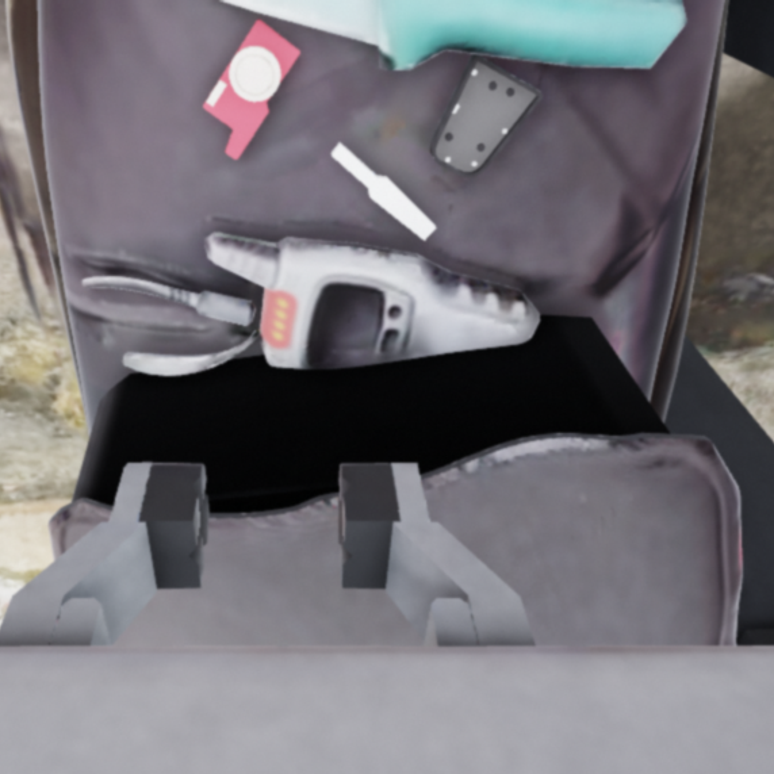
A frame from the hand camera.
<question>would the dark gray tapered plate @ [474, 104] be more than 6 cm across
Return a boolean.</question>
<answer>false</answer>
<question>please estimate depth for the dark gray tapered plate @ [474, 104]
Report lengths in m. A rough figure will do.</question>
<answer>Estimated at 0.26 m.</answer>
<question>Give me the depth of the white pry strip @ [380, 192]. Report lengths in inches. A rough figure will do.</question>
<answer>I'd estimate 11 in.</answer>
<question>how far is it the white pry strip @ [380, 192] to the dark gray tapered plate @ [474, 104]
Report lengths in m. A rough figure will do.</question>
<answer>Best guess: 0.05 m.</answer>
